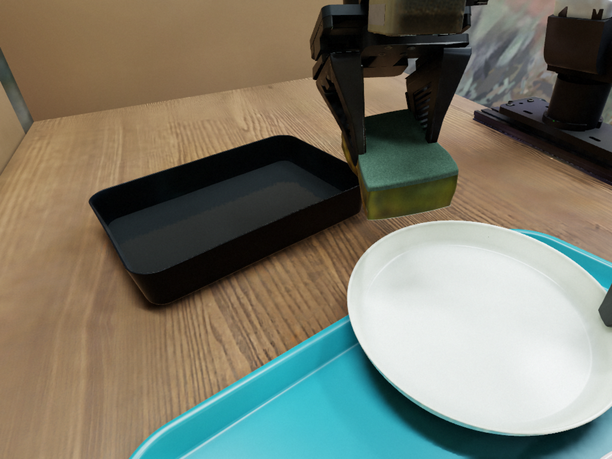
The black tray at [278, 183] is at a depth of 525 mm.
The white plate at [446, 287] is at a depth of 325 mm.
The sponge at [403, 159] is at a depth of 279 mm.
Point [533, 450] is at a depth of 240 mm.
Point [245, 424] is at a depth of 264 mm.
